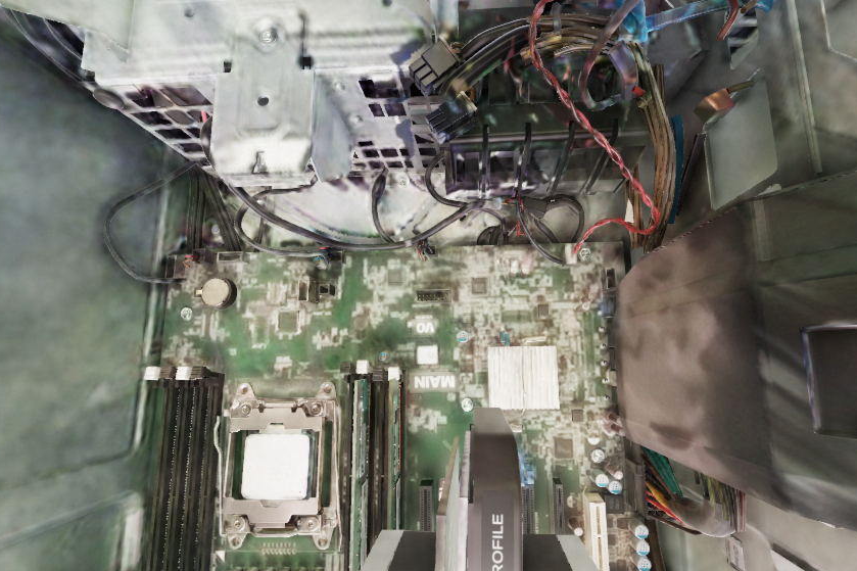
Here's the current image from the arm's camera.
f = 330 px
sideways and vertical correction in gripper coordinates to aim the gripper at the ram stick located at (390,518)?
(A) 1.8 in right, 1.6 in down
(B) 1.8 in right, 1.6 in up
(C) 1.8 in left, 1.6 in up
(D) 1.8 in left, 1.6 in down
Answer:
D
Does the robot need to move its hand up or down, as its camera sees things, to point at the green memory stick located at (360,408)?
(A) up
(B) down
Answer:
A
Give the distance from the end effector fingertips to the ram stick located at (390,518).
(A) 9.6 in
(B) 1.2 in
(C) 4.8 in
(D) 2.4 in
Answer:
C
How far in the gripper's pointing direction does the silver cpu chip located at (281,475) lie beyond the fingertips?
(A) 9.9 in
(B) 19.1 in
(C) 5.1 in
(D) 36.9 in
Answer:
C
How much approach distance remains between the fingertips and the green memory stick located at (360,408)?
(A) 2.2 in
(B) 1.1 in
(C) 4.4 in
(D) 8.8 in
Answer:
C
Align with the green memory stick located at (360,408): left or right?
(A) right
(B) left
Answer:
B
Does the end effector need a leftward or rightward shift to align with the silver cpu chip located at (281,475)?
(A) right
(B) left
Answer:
B
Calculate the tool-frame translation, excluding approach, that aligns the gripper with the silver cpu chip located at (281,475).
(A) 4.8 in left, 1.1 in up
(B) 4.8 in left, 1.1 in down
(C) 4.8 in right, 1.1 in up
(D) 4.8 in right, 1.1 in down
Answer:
B
